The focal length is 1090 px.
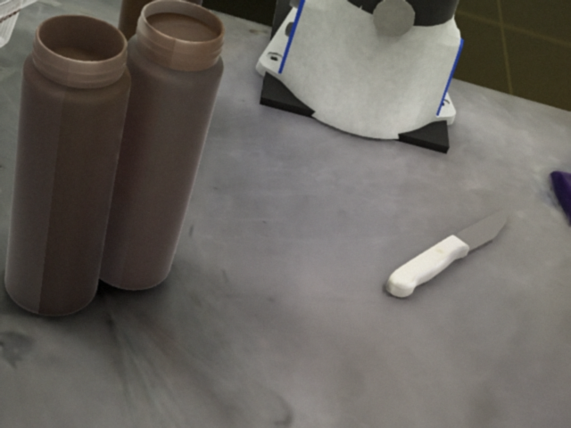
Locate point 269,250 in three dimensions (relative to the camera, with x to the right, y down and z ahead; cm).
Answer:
(-1.1, 2.6, 79.0)

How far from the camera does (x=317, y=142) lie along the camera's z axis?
3.024ft

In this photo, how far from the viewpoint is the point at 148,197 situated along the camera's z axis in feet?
2.189

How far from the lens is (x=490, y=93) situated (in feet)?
3.532

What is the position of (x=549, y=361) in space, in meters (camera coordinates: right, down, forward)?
(0.186, 0.104, 0.774)

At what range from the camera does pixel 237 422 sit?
653mm

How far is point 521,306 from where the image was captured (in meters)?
0.817

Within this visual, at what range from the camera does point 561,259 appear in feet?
2.885

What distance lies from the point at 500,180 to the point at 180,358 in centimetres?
38.8

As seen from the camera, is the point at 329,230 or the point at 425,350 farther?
the point at 329,230

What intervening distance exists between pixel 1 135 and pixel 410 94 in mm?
347

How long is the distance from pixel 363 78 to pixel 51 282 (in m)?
0.369

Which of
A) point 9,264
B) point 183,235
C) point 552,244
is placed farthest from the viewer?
point 552,244

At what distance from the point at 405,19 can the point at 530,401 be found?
1.088ft

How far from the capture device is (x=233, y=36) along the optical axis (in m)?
1.030

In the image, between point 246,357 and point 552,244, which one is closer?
point 246,357

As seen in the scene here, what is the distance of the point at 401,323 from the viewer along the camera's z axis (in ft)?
2.508
